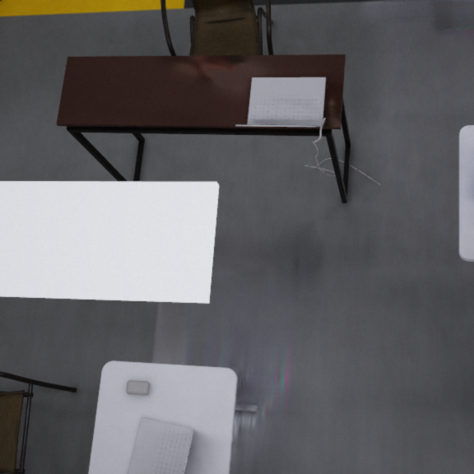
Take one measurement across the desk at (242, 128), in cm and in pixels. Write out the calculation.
Real span ~ 126.1 cm
Edge pixels: (66, 128), (348, 128)
Span in the image = 348 - 66 = 282 px
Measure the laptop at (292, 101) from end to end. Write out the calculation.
Real span ~ 32.1 cm
Edge pixels: (249, 101), (324, 102)
Span in the image = sqrt((324 - 249)**2 + (102 - 101)**2) = 75 px
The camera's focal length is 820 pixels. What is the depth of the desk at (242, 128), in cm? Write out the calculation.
Depth = focal length * real span / span in the image = 820 * 126.1 / 282 = 366.7 cm
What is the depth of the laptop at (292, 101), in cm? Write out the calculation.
Depth = focal length * real span / span in the image = 820 * 32.1 / 75 = 351.0 cm
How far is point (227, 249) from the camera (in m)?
4.369
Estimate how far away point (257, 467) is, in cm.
402.4
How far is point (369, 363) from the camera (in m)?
4.067
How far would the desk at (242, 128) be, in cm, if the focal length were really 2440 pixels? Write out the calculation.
Depth = focal length * real span / span in the image = 2440 * 126.1 / 282 = 1091.1 cm
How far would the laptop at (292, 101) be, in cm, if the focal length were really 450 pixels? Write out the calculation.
Depth = focal length * real span / span in the image = 450 * 32.1 / 75 = 192.6 cm
